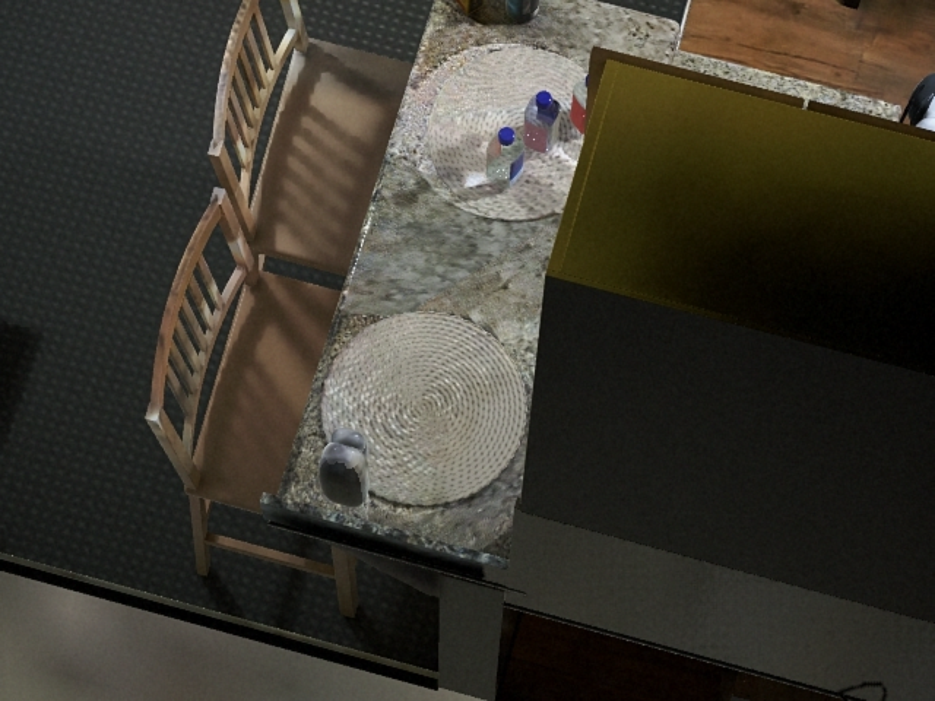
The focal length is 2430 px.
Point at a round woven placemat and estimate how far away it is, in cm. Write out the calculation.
Position in the image: (449, 380)
Edges: (358, 332), (492, 480)
Size in pixels = √((492 − 358)² + (480 − 332)²) = 200 px
Physical size ≈ 37.9 cm
Distance = focal length × physical size / size in pixels = 2430 × 37.9 / 200 = 460.5 cm
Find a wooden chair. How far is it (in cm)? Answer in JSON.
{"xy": [268, 424], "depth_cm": 479.6}
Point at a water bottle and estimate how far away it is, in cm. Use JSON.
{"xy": [544, 140], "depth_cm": 462.3}
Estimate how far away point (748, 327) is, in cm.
297.6
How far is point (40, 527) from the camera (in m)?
5.422
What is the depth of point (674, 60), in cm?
489.4
